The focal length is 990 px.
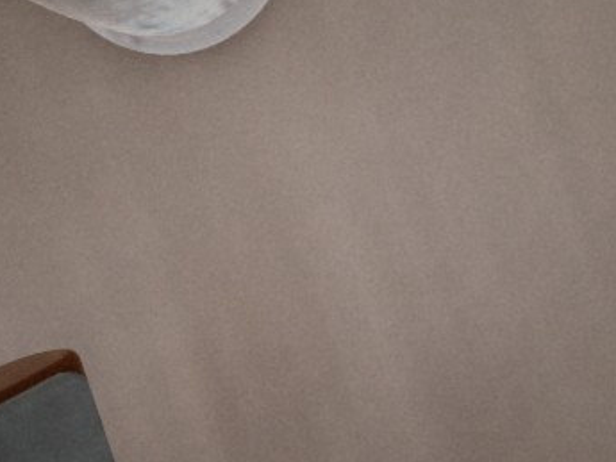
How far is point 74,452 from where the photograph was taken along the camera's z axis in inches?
5.39

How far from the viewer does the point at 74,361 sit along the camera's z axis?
0.475ft

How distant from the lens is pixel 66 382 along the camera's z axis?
0.138m

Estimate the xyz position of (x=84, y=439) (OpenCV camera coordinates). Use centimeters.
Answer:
(-3.1, 2.9, 13.9)

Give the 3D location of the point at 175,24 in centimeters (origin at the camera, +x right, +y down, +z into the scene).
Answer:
(-3.0, -4.7, 22.6)

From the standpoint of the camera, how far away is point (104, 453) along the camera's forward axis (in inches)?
5.56

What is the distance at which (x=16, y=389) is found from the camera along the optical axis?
0.443ft

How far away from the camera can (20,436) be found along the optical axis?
13.0 centimetres

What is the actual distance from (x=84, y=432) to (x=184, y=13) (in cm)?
11.1

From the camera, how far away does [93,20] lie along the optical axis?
0.212 m

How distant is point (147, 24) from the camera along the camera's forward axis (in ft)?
0.718

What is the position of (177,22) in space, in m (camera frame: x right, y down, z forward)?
(-0.029, -0.047, 0.225)

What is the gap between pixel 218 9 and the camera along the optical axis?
0.233 m
